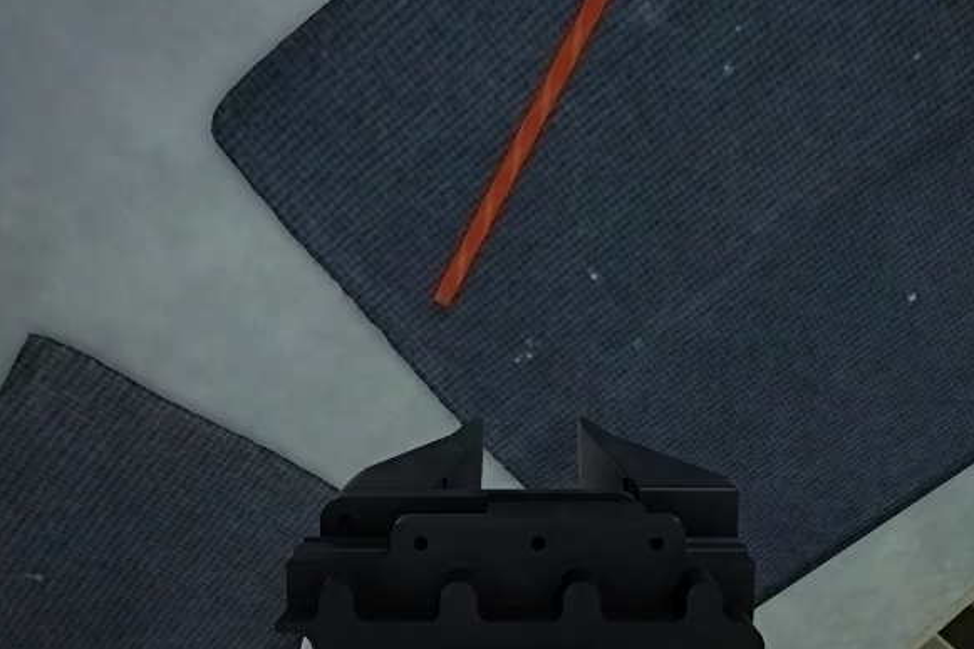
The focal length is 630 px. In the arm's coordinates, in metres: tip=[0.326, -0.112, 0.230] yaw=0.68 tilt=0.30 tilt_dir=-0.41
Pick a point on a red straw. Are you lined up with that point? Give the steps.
Red straw: at (592, 5)
Spot straight below the gripper: (490, 315)
Offset right in the picture ≈ 0.047 m
Offset up in the picture ≈ 0.142 m
Picture right, in the arm's axes = (cos(yaw), sin(yaw)) = (cos(0.68), sin(0.68)) = (0.778, 0.629)
Picture up, in the arm's axes = (-sin(yaw), cos(yaw)) = (-0.629, 0.778)
Move = offset right × picture right + offset up × picture up = 0.047 × (0.778, 0.629) + 0.142 × (-0.629, 0.778) = (-0.053, 0.140) m
Goal = tip + move = (0.326, -0.112) + (-0.053, 0.140) = (0.273, 0.028) m
Length of the move = √((-0.053)² + 0.140²) = 0.150 m
Lined up (within 0.02 m)? 0.150 ≥ 0.02, so no
